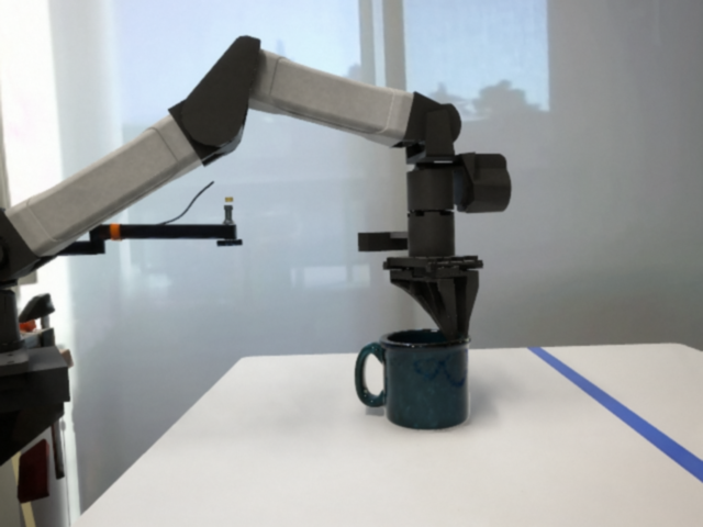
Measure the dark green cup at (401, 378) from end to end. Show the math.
True span ≈ 13.1 cm
Endpoints: (354, 378), (468, 380)
Span in the image = sqrt((468 - 354)^2 + (380 - 378)^2) = 114 px
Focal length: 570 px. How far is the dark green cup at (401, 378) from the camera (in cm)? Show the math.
Distance = focal length * true span / span in the image = 570 * 13.1 / 114 = 65.5 cm
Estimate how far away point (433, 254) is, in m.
0.67
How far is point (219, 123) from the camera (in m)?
0.60
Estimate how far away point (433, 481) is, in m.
0.48
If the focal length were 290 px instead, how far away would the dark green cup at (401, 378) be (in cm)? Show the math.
Distance = focal length * true span / span in the image = 290 * 13.1 / 114 = 33.3 cm
